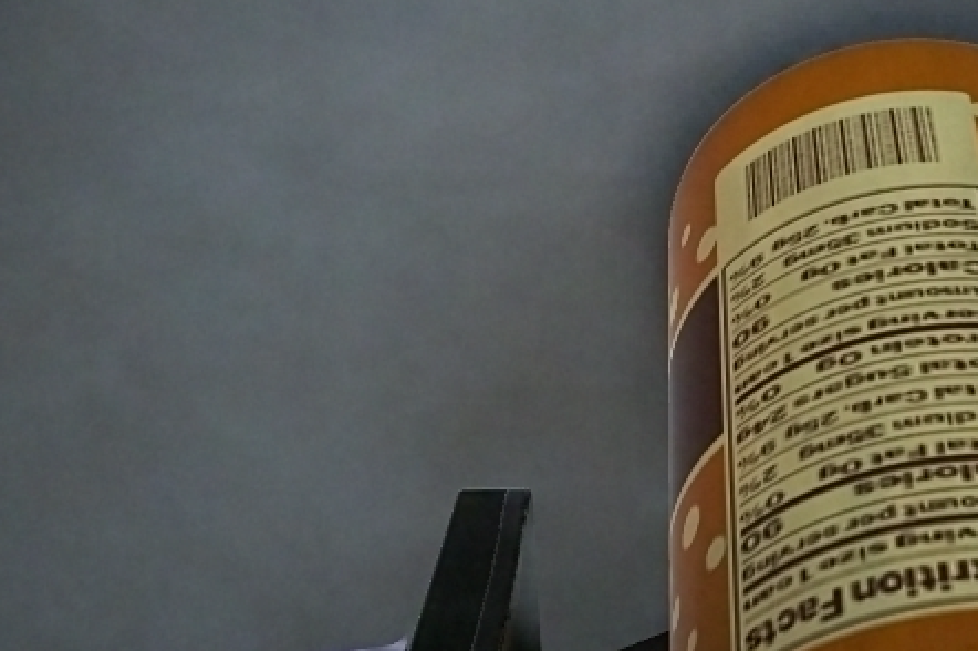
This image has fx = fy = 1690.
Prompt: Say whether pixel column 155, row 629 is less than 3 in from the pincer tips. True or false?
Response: False.

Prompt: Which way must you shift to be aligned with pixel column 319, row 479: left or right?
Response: Left.

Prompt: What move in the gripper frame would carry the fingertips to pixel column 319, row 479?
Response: Left: 3.3 in; down: 1.2 in; forward: 3.1 in.

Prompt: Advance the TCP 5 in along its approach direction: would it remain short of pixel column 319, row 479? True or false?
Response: False.

